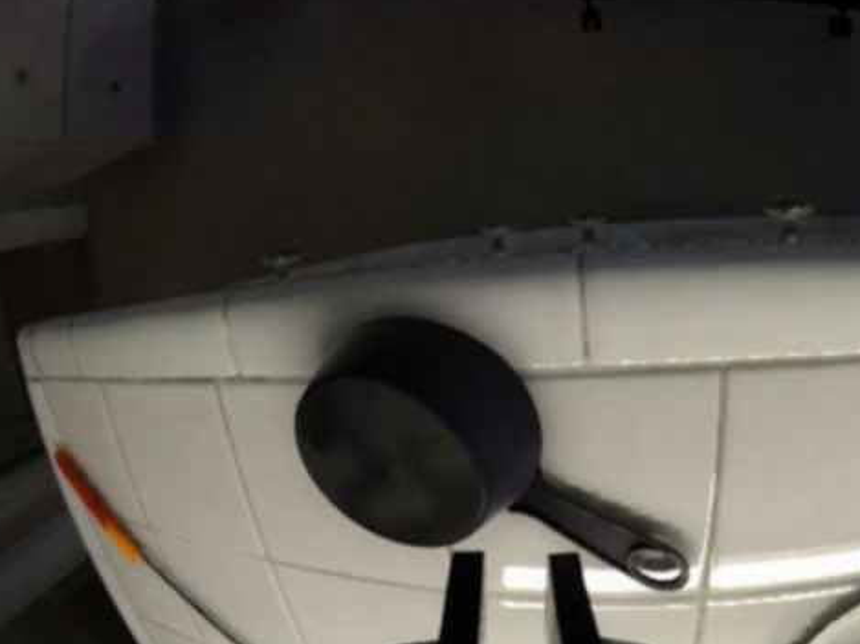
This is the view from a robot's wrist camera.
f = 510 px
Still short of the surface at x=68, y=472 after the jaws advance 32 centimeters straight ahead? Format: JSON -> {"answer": false}
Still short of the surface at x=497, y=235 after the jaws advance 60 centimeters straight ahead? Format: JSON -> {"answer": false}
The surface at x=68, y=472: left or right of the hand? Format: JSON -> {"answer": "left"}
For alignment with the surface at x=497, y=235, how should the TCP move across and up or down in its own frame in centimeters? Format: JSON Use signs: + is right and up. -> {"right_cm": -0.5, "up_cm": 5.8}
